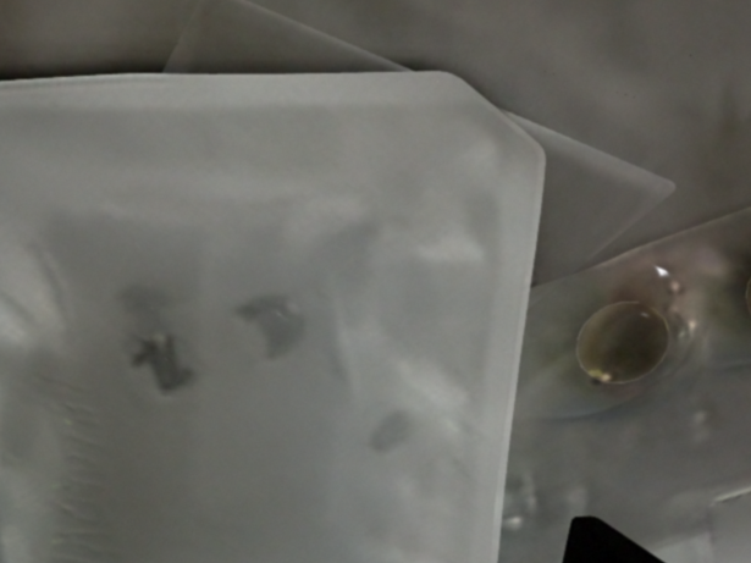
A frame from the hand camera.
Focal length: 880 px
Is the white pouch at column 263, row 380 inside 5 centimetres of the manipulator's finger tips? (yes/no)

Yes.

